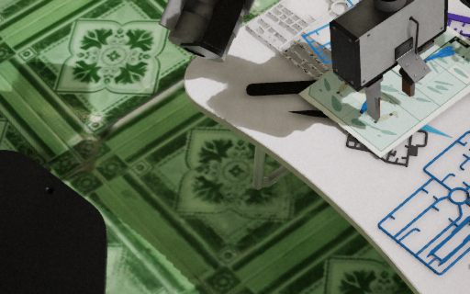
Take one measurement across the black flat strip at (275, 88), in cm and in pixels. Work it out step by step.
Physical size ≈ 7.9 cm
Edges: (246, 90), (308, 86)
Apparent size = sqrt((308 - 246)^2 + (90 - 86)^2) = 62 px
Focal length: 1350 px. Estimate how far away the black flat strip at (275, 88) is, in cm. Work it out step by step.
Depth = focal length * physical size / apparent size = 1350 * 7.9 / 62 = 172.0 cm
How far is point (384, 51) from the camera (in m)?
1.520
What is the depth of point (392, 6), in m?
1.490
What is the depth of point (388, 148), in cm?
162.7
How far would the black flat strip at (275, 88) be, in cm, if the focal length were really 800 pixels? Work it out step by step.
Depth = focal length * physical size / apparent size = 800 * 7.9 / 62 = 101.9 cm
